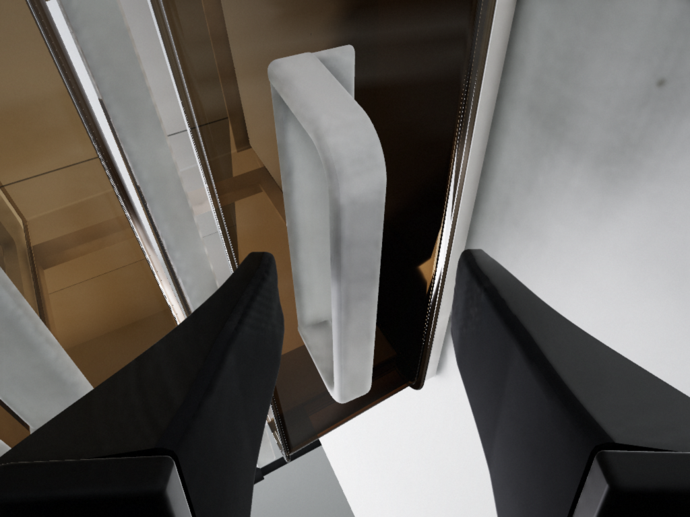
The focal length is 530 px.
<question>Would pixel (232,373) be more than 40 mm from the camera in this shot? (Y/N)</question>
<answer>Y</answer>
<question>Would pixel (265,295) be more than 60 mm from the camera in this shot? (Y/N)</question>
<answer>Y</answer>
<question>Would pixel (346,255) be more than 50 mm from the camera in this shot? (Y/N)</question>
<answer>Y</answer>
<question>Would pixel (201,375) be more than 40 mm from the camera in this shot? (Y/N)</question>
<answer>Y</answer>
<question>Would pixel (481,222) be more than 100 mm from the camera in this shot? (Y/N)</question>
<answer>Y</answer>
<question>Would pixel (560,382) be more than 100 mm from the camera in this shot? (Y/N)</question>
<answer>N</answer>
<question>Pixel (641,0) is how far from the camera? [millimeters]</question>
<answer>105 mm</answer>
<question>Measure how far pixel (641,0) and pixel (201,375) are from each other. [millimeters]</question>
<answer>108 mm</answer>
